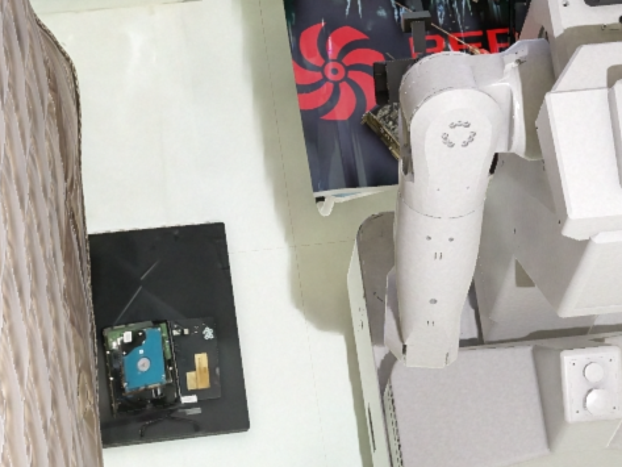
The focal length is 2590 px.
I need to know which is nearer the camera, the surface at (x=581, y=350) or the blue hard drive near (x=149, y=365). surface at (x=581, y=350)
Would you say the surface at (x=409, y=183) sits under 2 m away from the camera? No
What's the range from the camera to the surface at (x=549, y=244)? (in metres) 3.41
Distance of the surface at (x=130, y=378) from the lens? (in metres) 4.22
